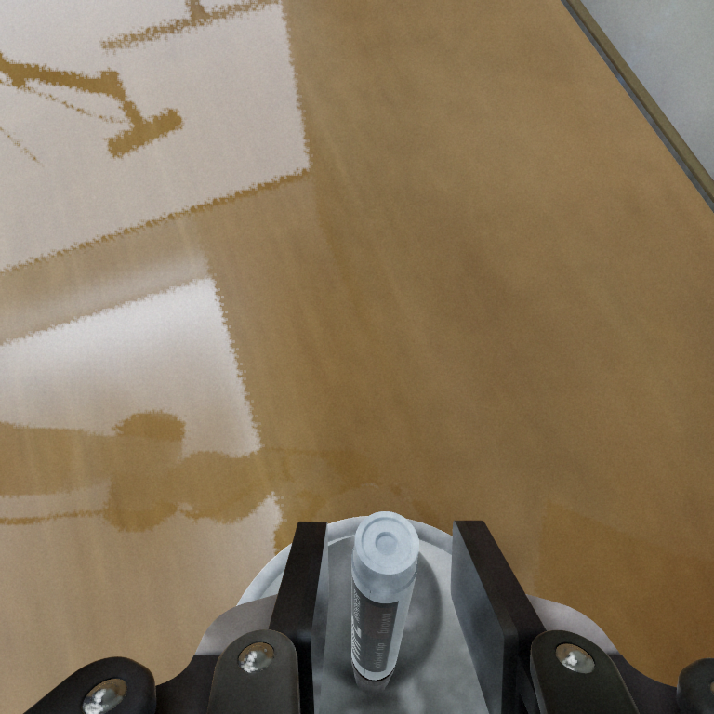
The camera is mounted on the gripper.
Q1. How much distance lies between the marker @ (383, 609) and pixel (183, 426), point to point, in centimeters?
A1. roughly 15.4 centimeters

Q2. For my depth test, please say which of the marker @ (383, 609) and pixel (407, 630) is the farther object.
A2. pixel (407, 630)

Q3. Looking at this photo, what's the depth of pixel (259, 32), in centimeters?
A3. roughly 29.8 centimeters

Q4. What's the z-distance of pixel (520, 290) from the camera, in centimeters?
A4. roughly 24.2 centimeters

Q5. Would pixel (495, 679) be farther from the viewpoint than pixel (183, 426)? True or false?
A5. false

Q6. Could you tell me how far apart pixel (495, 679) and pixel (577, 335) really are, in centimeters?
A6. roughly 20.4 centimeters

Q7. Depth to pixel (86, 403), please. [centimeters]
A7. roughly 22.6 centimeters

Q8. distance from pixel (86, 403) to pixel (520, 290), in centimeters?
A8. roughly 25.7 centimeters

